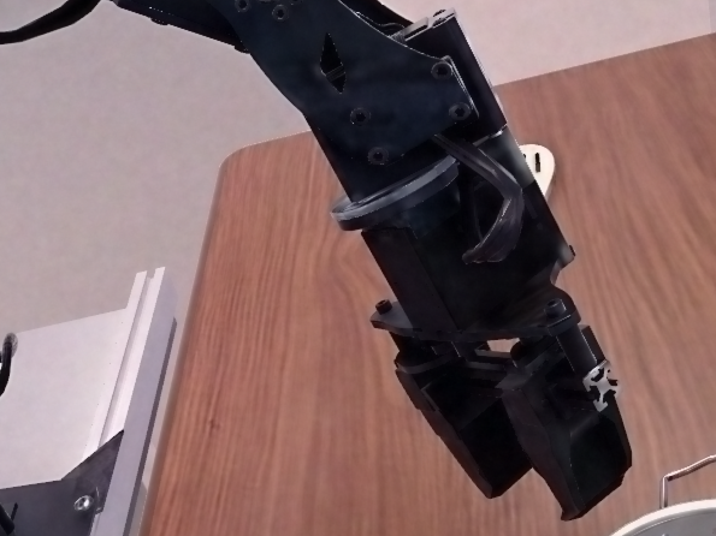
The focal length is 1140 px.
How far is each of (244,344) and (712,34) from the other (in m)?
0.35

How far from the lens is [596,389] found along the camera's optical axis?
0.982 ft

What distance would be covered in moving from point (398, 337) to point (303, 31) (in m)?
0.12

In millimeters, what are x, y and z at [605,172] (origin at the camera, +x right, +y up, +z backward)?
(131, 50, -607)

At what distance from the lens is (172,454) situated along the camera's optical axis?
50.8 centimetres

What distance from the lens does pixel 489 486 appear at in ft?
1.19

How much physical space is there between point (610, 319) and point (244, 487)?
0.18 meters

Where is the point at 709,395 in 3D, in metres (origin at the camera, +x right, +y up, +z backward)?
(0.138, -0.051, -0.449)

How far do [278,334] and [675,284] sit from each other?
0.19 metres

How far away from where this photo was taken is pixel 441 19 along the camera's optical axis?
0.988 feet

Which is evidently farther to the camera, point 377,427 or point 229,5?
point 377,427

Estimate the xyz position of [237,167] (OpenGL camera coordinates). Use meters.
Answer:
(-0.077, 0.064, -0.731)

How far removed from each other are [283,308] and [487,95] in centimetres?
29.4

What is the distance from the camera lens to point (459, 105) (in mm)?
295

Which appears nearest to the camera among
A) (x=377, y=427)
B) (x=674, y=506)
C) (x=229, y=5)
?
(x=229, y=5)

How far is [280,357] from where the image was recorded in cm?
54.8

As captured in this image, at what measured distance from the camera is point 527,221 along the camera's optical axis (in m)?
0.33

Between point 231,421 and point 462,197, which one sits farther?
point 231,421

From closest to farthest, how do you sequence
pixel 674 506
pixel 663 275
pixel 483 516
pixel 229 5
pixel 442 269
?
pixel 229 5
pixel 442 269
pixel 674 506
pixel 483 516
pixel 663 275

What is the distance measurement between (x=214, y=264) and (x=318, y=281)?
0.07 meters

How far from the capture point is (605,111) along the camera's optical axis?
662 millimetres

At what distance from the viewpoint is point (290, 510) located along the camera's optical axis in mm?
458

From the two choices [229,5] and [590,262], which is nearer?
[229,5]
